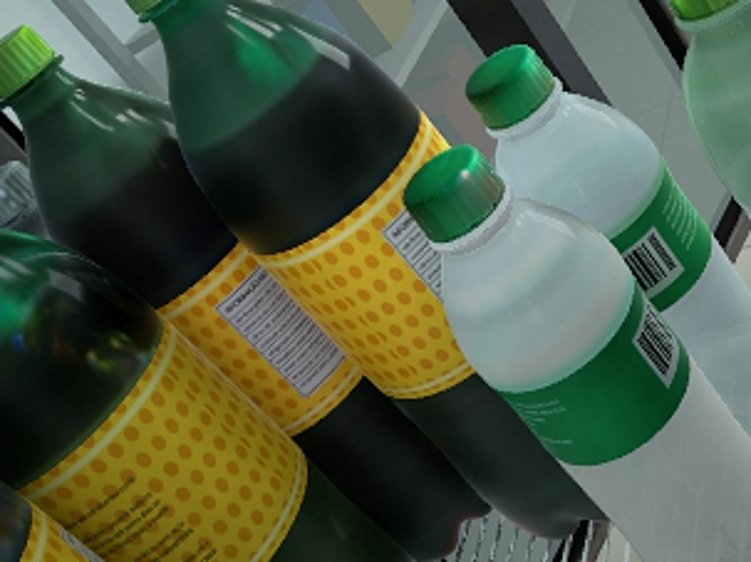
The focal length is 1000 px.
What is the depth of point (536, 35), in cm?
69.7
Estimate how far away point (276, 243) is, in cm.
37.2
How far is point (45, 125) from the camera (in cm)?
40.0
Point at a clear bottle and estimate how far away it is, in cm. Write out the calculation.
Pixel: (690, 516)
Edge pixels: (557, 461), (691, 354)
Apparent size = √((691 - 557)² + (461 - 354)²) = 171 px
Actual size ≈ 6.0 cm
Depth = focal length × actual size / apparent size = 1000 × 6.0 / 171 = 35.1 cm
